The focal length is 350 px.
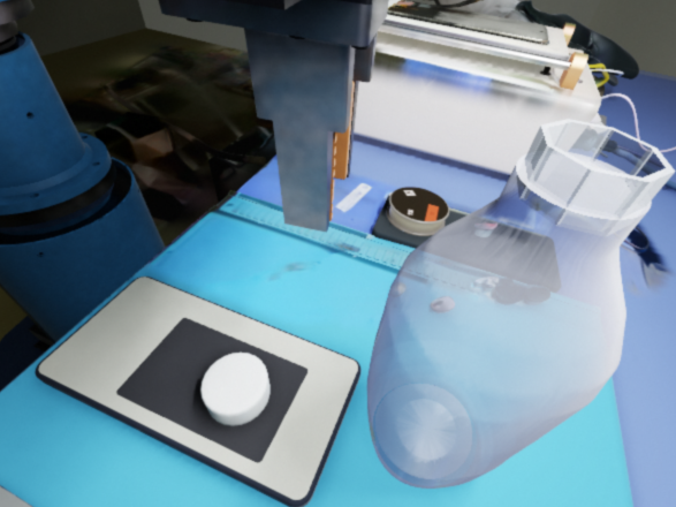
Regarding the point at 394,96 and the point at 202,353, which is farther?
the point at 394,96

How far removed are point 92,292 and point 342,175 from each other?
0.371 metres

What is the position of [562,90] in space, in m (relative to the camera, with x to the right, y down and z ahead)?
(0.193, -0.140, 0.285)

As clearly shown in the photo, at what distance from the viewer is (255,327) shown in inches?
8.01

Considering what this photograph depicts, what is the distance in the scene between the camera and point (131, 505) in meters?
0.152

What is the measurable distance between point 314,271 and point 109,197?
11.29 inches

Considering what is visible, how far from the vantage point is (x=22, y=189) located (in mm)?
324

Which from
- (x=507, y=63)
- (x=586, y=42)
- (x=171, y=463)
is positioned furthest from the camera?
(x=586, y=42)

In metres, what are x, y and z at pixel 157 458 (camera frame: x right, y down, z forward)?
(-0.081, 0.093, 0.164)

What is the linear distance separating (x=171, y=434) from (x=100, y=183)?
11.66 inches

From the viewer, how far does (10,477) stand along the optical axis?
6.22 inches

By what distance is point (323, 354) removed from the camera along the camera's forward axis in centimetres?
19.4

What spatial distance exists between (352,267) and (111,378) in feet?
0.494

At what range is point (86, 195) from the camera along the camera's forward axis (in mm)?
350

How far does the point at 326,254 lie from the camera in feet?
0.846

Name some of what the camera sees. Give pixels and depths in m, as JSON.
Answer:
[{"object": "spool", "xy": [408, 214], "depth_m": 0.265}, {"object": "phone", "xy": [136, 362], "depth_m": 0.187}, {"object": "clear plastic bottle", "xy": [446, 349], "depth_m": 0.084}]

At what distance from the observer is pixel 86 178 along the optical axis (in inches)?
13.62

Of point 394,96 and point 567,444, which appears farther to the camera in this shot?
point 394,96
